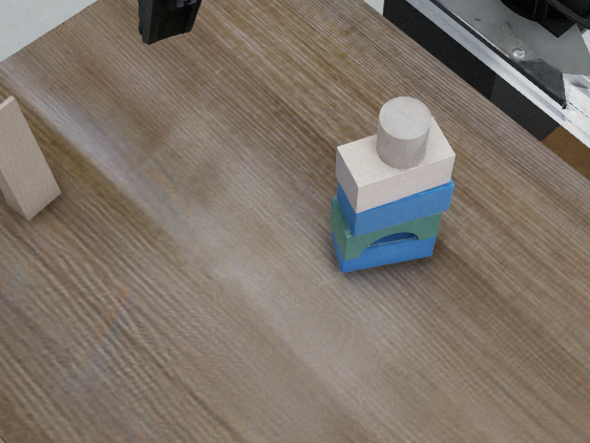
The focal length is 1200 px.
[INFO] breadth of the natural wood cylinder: 28 millimetres
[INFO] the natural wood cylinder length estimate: 41 millimetres
